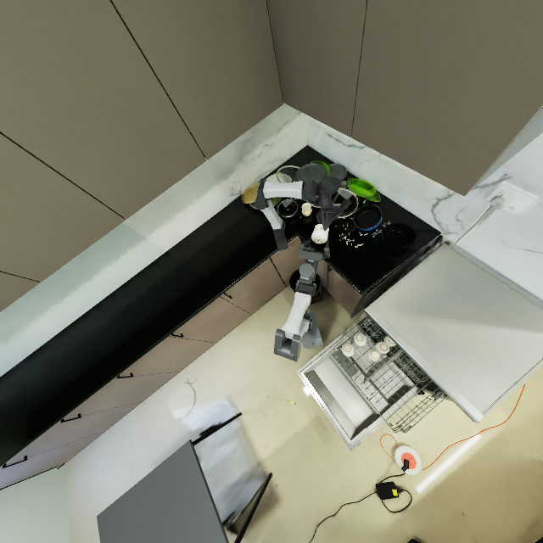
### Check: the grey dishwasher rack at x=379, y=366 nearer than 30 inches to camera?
no

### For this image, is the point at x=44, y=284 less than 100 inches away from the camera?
yes

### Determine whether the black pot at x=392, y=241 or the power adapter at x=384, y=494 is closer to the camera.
the black pot

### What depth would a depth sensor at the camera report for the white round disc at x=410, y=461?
53.8 inches

